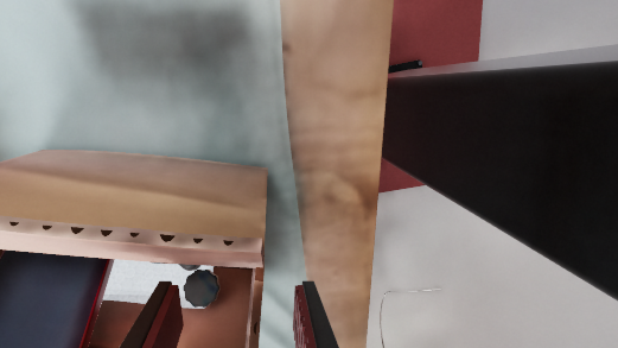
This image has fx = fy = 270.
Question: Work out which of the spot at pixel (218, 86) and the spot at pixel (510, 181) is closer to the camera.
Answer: The spot at pixel (218, 86), by the look of it.

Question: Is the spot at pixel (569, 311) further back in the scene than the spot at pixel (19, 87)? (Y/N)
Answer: Y

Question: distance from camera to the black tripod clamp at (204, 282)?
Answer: Approximately 20.4 cm.

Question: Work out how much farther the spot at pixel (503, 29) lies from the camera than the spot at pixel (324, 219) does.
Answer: Depth difference is 51.4 cm.

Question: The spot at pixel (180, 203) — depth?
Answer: Estimated at 14.9 cm.

